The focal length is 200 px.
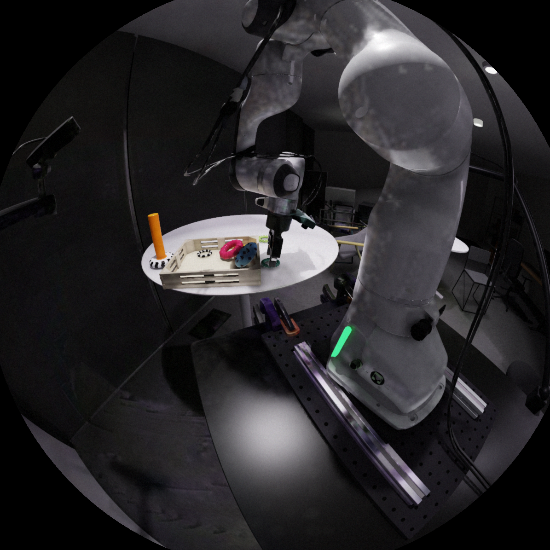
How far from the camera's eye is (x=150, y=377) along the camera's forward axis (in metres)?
1.319

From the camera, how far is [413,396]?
175 mm

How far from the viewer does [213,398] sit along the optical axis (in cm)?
28.5

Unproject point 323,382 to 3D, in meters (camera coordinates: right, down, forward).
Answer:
(0.072, 0.162, 0.273)

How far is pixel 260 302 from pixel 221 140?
6.568ft

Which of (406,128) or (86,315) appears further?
(86,315)

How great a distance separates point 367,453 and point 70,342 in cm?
158.6

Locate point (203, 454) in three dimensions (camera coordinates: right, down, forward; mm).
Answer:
(-456, 1104, 865)

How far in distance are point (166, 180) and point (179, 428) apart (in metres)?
1.813

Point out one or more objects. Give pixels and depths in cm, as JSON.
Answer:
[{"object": "orange post", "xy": [156, 229], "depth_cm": 62.2}, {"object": "big blue ring", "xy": [247, 257], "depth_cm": 62.0}]

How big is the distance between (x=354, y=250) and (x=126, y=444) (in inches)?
114.24

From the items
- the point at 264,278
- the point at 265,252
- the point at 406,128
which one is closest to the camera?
the point at 406,128

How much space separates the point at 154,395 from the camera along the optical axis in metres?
1.183

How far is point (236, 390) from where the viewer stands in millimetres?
302

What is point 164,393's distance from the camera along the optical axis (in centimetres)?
121.4

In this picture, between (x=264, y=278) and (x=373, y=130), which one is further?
(x=264, y=278)

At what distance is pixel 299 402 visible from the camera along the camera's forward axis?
284 millimetres

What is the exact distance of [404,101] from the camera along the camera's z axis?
0.225ft
